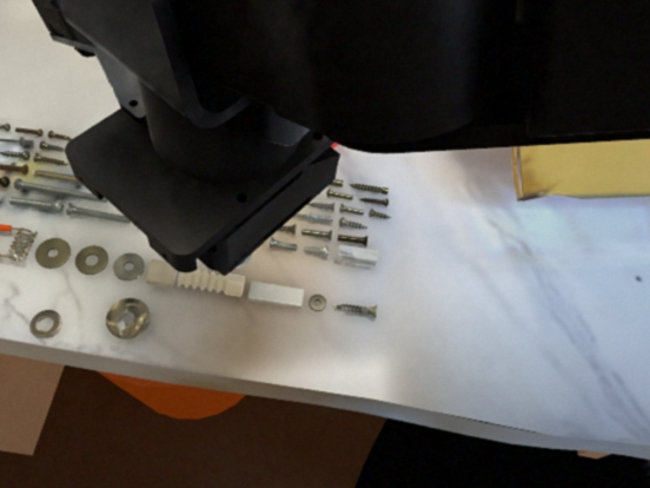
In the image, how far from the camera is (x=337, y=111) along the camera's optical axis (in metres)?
0.13

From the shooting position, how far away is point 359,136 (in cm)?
13.1

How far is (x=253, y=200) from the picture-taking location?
0.695ft

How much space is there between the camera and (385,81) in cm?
11.9

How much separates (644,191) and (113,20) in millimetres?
330

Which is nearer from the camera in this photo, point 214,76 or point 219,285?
point 214,76

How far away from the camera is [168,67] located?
0.483 ft

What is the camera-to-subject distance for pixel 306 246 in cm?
40.1

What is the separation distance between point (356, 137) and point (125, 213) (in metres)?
0.11

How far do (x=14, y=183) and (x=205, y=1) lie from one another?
1.037 ft

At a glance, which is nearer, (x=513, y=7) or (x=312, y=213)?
(x=513, y=7)

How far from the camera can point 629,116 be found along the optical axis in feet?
0.39

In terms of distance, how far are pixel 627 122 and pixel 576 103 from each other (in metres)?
0.01

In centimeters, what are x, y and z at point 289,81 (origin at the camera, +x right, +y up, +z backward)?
(-0.8, 3.6, -13.2)

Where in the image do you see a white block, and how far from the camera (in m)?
(294,294), 0.384 m

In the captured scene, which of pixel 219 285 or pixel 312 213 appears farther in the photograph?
pixel 312 213

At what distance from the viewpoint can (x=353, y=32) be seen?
0.368 feet

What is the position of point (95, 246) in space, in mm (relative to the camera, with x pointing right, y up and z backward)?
(-145, -2, -387)
